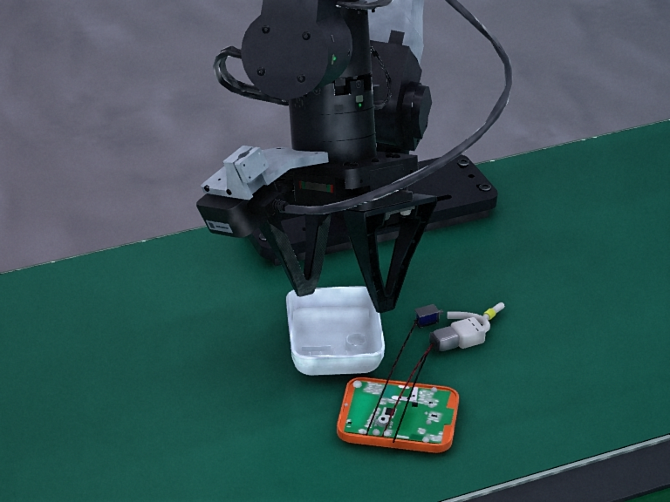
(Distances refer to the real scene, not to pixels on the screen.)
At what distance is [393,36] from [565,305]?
0.236 metres

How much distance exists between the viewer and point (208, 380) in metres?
1.289

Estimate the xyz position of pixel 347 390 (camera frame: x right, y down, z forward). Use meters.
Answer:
(0.009, 0.096, 1.266)

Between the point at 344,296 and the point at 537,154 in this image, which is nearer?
the point at 344,296

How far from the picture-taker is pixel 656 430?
4.106 feet

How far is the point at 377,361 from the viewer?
1.279m

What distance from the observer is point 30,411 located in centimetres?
125.9

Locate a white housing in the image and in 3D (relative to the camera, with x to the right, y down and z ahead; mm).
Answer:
[328, 346], at (-5, 68, 1311)

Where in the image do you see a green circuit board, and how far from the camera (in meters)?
(418, 427), 1.237 meters

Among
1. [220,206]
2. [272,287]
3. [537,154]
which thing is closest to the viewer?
[220,206]

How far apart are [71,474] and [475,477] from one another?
265mm

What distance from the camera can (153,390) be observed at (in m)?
1.279

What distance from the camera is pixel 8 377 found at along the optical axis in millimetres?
1289

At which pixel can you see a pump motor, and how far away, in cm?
(473, 334), 131.5 cm

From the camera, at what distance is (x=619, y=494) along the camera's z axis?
3.945ft

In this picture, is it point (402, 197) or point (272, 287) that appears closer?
point (402, 197)

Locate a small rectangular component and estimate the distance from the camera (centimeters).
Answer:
(429, 315), 133.7 centimeters

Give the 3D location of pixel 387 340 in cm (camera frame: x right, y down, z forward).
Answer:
(3.8, 6.4, 132.8)

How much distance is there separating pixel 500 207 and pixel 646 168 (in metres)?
0.138

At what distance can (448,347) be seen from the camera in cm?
131.4

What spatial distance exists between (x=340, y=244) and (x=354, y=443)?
22.2cm
